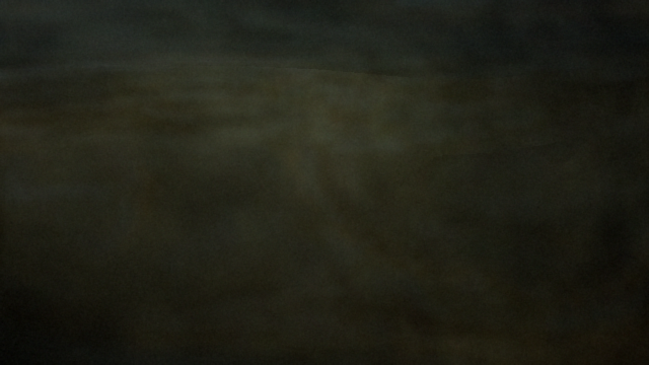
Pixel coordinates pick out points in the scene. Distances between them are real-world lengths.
Q1. How far is it from the spot at pixel (34, 292) over to the spot at pixel (434, 257)?
A1. 1.0 inches

Q2. distance from camera to the spot at pixel (34, 292)?
A2. 1.5 inches

Q3. Please give distance of the spot at pixel (85, 51) from the spot at pixel (198, 129).
A3. 0.3 inches

Q4. In this image, is the spot at pixel (198, 129) over 3 inches away from the camera? (yes/no)
A4. no

Q5. I want to know how far the spot at pixel (301, 322) is from the camera.
A5. 1.7 inches

Q6. What's the depth of the spot at pixel (641, 288) in this frame?
A6. 2.0 inches

Q7. What's the depth to the spot at pixel (51, 31)?
A7. 1.6 inches

Q8. Next, the distance between the spot at pixel (301, 322) and the spot at pixel (641, 288).
A8. 1.1 inches

